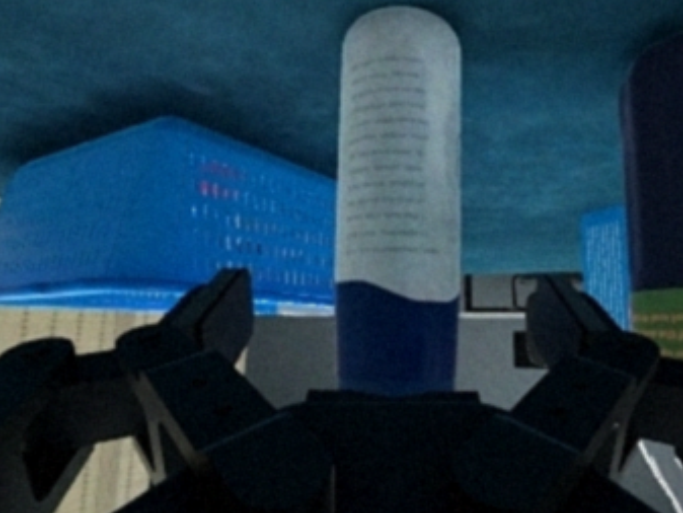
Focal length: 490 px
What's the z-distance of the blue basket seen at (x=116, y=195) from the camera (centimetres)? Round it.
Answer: 30 centimetres.
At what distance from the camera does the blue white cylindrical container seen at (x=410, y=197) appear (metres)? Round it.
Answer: 0.17 metres.
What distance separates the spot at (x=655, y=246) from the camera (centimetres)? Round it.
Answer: 17 centimetres.
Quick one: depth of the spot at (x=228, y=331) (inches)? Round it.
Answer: 5 inches.
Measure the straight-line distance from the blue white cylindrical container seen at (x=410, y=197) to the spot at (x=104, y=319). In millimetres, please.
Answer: 1234 millimetres.
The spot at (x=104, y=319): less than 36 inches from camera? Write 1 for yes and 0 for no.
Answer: 0
